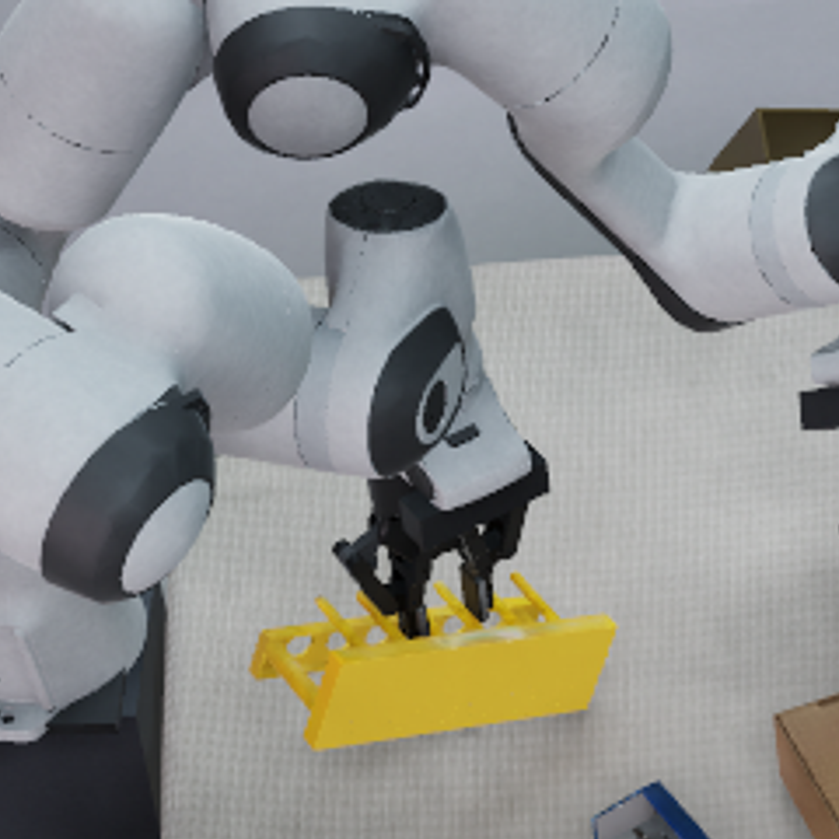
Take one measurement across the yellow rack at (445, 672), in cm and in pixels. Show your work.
True size: about 22.4 cm
Edge pixels: (284, 678), (618, 627)
Size in the image = sqrt((618 - 284)^2 + (678 - 627)^2) = 338 px
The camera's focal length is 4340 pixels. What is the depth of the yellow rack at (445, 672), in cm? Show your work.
Distance = focal length * true size / size in the image = 4340 * 22.4 / 338 = 287.6 cm
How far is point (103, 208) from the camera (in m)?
2.591
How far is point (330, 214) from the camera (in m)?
2.554
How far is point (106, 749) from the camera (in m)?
2.903
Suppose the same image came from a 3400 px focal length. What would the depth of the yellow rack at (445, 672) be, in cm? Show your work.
Distance = focal length * true size / size in the image = 3400 * 22.4 / 338 = 225.3 cm
